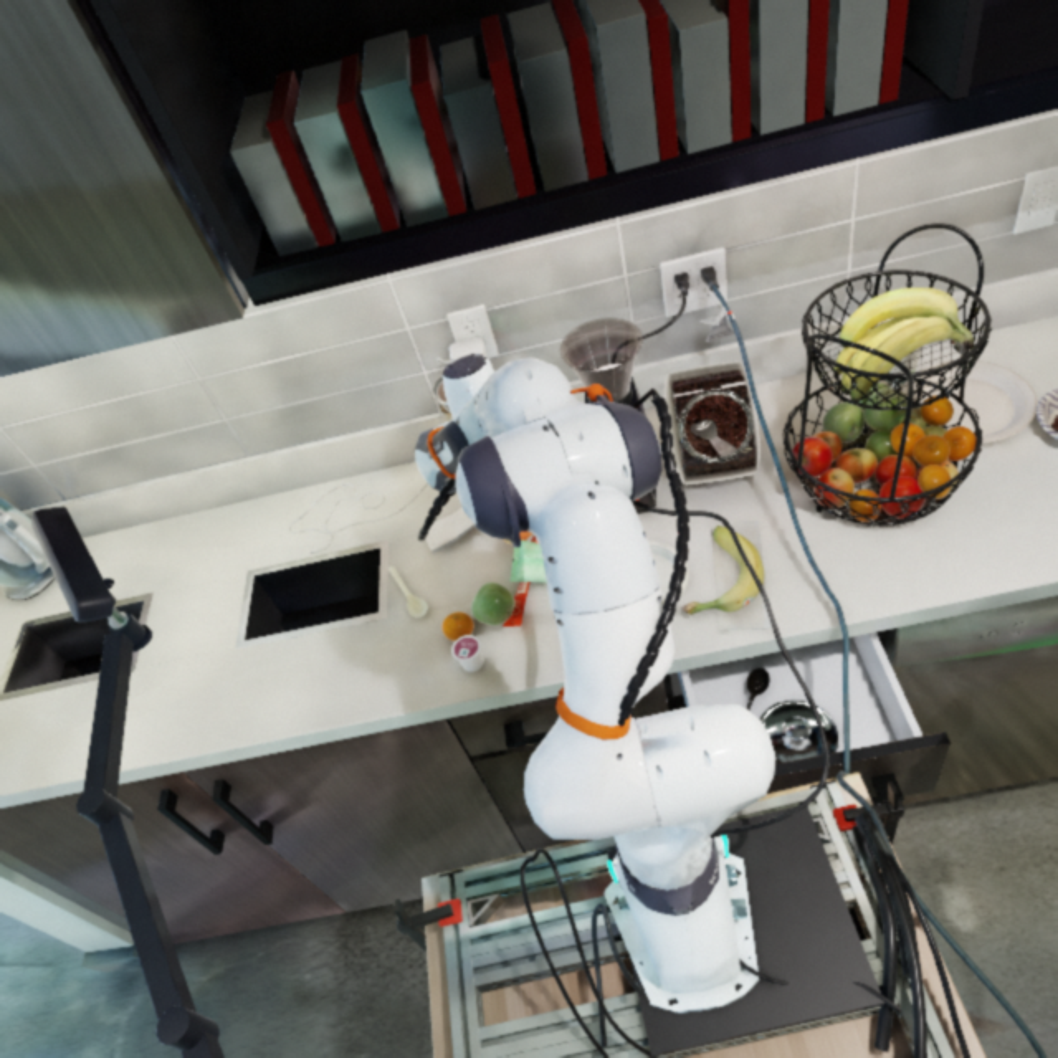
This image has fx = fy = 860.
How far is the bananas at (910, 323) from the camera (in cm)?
122.4
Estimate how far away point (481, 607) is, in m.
1.433
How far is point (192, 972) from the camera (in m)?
2.064
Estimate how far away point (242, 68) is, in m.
1.205
